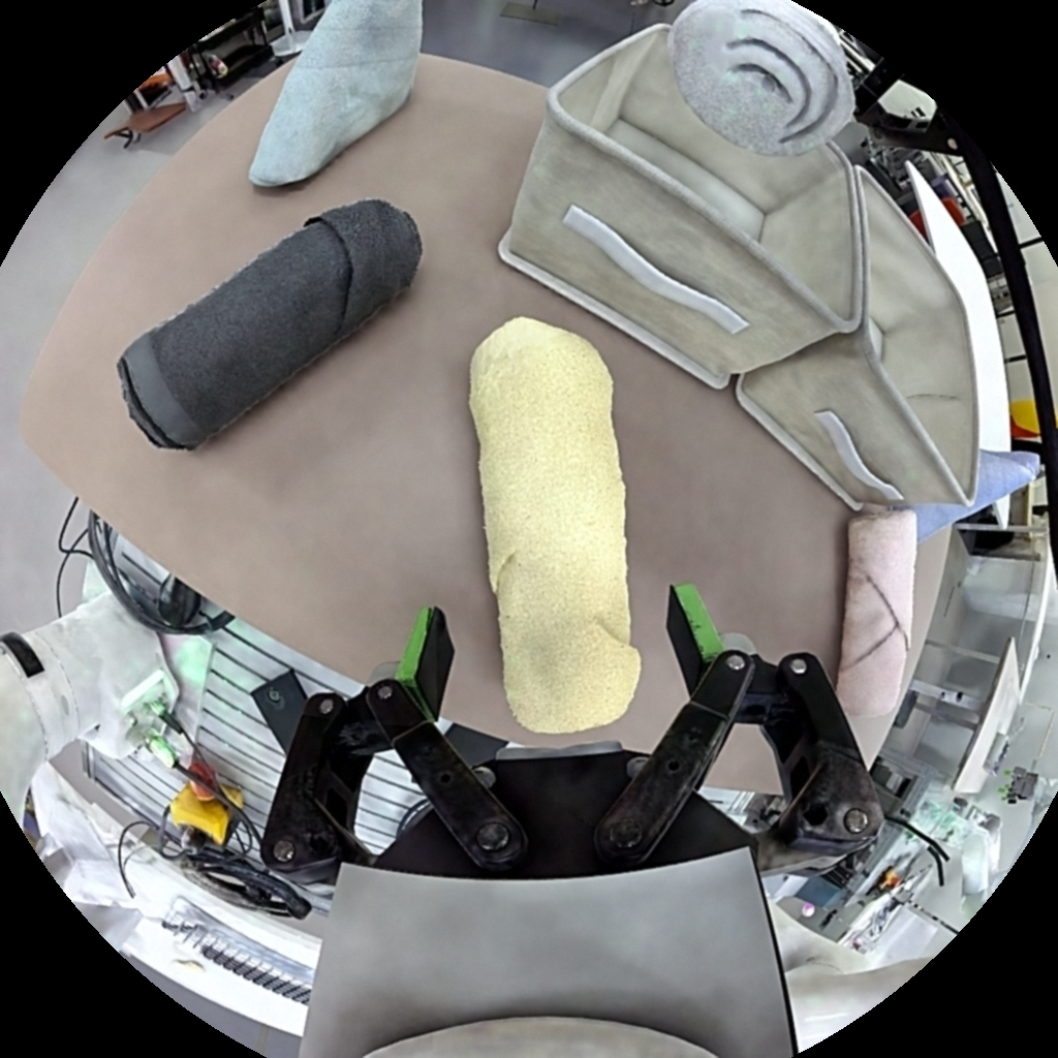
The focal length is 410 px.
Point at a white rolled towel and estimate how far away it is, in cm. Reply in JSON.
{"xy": [733, 124], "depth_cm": 9.9}
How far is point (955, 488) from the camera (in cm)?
19.4
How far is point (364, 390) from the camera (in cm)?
24.9
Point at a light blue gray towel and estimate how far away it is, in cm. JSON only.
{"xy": [353, 102], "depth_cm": 18.1}
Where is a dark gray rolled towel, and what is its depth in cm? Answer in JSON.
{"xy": [206, 344], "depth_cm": 15.6}
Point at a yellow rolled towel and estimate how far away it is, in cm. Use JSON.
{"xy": [578, 572], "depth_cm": 19.6}
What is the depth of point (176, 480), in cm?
22.1
